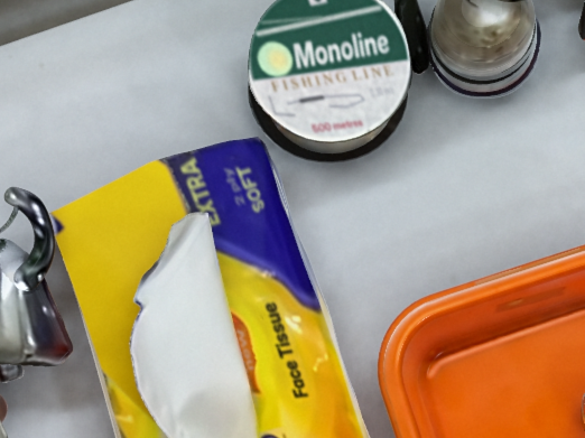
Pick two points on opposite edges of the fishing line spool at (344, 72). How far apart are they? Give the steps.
Actual size ≈ 7.5 cm
Edges: (247, 72), (412, 72)
Size in the image = 412 - 247 = 165 px
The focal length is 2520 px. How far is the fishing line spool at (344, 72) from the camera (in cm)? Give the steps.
Distance from the camera = focal length · actual size / size in the image = 2520 · 7.5 / 165 = 114.5 cm
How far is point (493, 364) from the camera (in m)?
1.18
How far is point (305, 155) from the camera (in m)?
1.21
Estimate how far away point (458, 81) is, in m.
1.18
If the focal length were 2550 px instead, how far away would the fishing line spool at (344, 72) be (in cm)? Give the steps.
Distance from the camera = focal length · actual size / size in the image = 2550 · 7.5 / 165 = 115.9 cm
